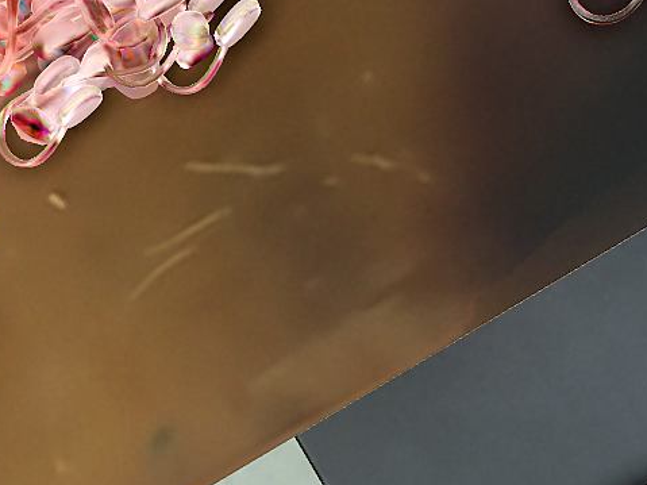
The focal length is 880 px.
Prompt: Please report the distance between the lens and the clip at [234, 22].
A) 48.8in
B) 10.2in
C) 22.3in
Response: B

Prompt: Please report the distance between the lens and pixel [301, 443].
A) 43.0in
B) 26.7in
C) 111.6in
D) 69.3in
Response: B

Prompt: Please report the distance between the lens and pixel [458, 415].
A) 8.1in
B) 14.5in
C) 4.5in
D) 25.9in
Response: D

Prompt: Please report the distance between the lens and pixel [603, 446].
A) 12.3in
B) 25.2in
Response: B

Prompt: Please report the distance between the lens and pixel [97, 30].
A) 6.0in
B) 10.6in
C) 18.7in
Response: B

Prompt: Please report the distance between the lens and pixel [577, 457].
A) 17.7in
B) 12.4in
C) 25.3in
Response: C

